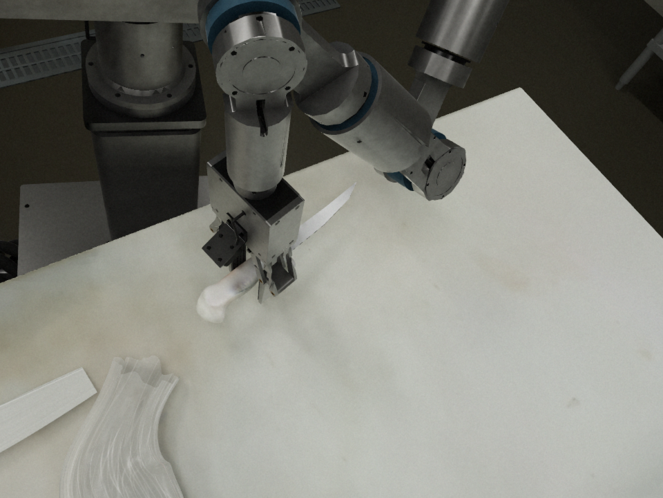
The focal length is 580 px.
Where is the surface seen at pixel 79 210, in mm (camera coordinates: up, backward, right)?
(87, -1287, -568)

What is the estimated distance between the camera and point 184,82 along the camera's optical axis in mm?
729

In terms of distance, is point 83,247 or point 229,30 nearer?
point 229,30

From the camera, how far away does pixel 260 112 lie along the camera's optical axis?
427 millimetres

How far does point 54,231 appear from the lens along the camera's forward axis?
4.093 ft

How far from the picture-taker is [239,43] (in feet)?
1.086

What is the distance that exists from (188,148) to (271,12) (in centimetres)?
46.5

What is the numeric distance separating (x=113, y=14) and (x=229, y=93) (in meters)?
0.275

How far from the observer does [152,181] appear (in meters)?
0.825

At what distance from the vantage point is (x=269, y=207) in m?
0.477

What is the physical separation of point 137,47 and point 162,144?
0.485 ft

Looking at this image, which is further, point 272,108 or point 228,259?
point 228,259

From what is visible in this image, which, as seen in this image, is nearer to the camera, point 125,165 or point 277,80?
point 277,80

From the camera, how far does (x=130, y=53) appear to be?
0.651 meters

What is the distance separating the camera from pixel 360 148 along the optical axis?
48.2 cm

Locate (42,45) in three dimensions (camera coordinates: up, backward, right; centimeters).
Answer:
(68.1, -190.5, -96.7)

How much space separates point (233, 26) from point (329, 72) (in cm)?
10.8
